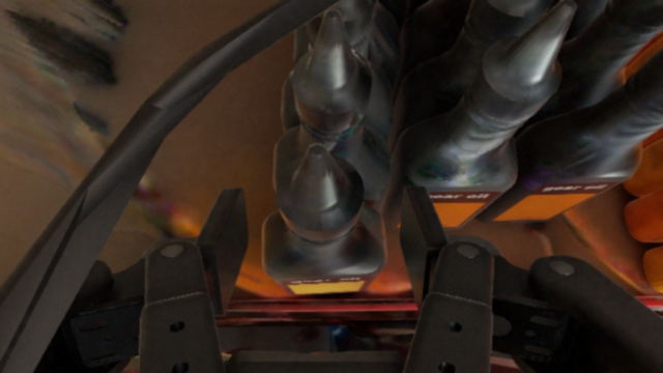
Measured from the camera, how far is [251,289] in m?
0.287

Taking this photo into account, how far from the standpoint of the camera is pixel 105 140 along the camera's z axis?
31.9 cm

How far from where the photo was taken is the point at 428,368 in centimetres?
6.1

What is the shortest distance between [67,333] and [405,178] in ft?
0.522

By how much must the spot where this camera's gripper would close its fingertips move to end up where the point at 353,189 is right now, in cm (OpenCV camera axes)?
(0.9, -0.6, -1.8)

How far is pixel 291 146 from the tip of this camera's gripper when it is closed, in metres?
0.060

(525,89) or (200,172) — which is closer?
(525,89)

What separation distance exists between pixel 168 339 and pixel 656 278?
1.076 feet

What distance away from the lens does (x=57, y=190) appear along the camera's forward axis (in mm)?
306

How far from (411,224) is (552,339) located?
4.6 centimetres

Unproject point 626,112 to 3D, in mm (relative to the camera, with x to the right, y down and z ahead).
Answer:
(120, -30, 173)

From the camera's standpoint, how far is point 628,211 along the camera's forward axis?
0.303 metres

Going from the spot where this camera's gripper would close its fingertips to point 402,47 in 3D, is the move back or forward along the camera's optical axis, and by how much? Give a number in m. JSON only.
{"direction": "forward", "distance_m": 0.102}

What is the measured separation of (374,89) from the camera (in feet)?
0.677

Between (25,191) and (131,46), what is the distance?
137 millimetres

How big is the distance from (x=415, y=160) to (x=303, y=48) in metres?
0.085

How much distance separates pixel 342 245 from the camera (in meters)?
0.160

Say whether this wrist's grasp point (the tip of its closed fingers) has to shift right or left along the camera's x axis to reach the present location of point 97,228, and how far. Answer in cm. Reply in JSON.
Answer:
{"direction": "left", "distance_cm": 2.6}

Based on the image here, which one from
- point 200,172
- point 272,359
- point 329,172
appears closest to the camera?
point 272,359

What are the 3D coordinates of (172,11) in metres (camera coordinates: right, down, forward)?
(-0.134, -0.147, 0.358)

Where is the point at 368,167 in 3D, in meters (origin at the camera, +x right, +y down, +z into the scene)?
(0.017, -0.009, 0.194)

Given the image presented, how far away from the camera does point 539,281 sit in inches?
3.49

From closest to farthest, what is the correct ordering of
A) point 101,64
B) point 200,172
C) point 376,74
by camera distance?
point 376,74, point 200,172, point 101,64

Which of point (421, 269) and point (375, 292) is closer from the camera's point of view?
point (421, 269)

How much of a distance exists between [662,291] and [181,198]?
13.26 inches

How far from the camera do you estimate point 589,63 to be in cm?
20.0

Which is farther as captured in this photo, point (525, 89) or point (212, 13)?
point (212, 13)
